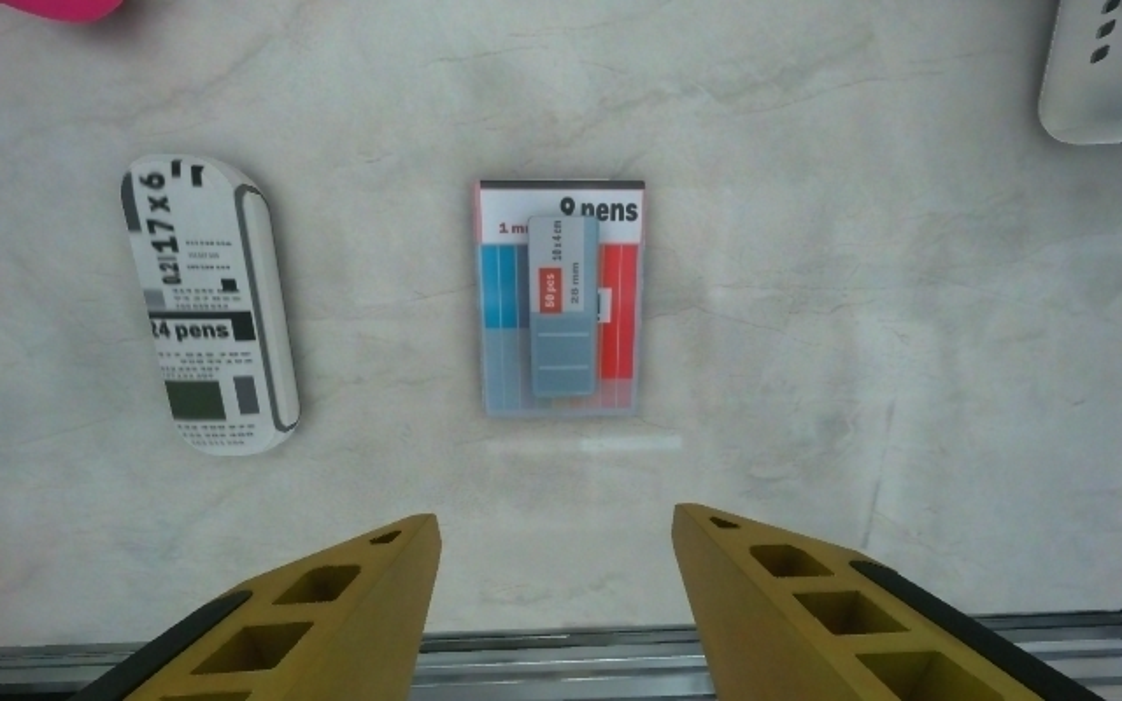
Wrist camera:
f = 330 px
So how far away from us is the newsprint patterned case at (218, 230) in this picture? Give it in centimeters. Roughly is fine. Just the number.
17
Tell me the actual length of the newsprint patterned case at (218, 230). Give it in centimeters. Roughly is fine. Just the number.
16
